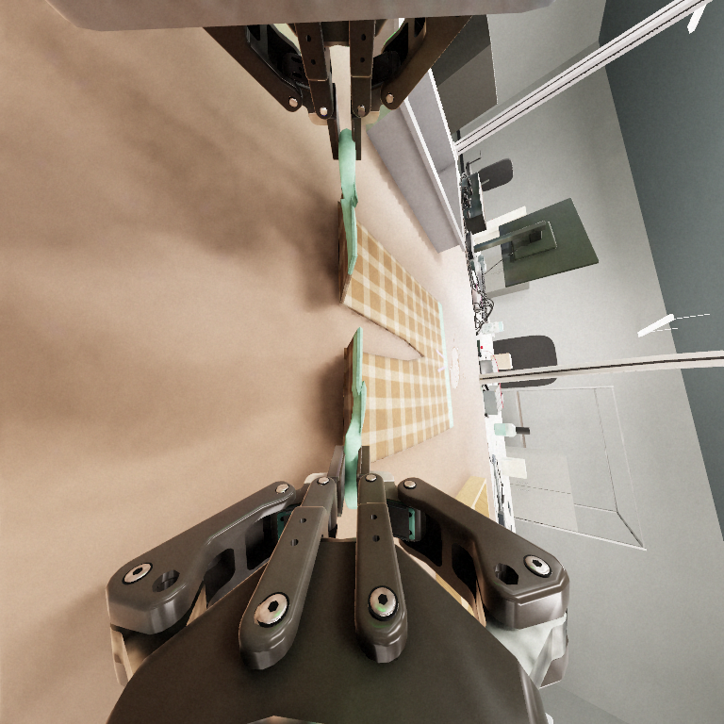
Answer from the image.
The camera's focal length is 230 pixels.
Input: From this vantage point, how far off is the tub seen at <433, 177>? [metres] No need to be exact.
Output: 0.42
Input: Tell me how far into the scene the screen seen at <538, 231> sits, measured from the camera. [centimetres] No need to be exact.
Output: 109
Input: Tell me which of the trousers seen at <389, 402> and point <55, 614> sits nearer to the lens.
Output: point <55, 614>
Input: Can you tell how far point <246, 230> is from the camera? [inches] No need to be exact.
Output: 7
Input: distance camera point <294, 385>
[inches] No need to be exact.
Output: 8
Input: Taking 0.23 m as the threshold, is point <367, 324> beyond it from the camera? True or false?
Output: true
